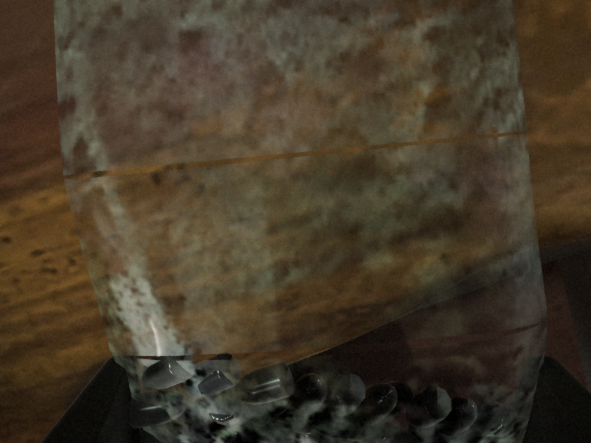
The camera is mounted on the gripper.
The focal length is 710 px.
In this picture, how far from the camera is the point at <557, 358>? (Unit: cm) Approximately 122.0 cm
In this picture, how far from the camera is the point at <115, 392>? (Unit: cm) Approximately 8.7 cm
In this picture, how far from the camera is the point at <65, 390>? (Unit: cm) Approximately 17.9 cm
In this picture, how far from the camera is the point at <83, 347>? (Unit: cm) Approximately 17.1 cm
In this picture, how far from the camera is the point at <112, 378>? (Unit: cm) Approximately 9.0 cm
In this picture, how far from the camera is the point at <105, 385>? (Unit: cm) Approximately 8.8 cm
